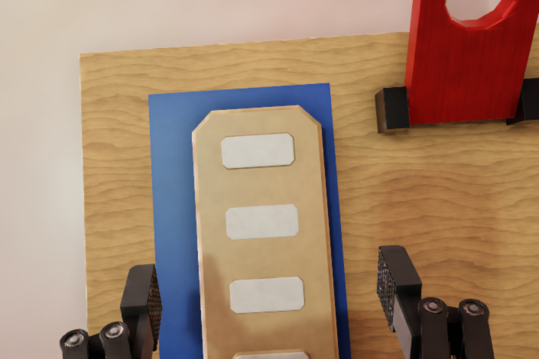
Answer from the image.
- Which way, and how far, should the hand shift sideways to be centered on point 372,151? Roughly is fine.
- right: 5 cm
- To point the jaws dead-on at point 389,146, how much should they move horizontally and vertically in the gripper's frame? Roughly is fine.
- right: 6 cm, up: 0 cm
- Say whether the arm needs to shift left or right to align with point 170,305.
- left
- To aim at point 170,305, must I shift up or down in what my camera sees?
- down
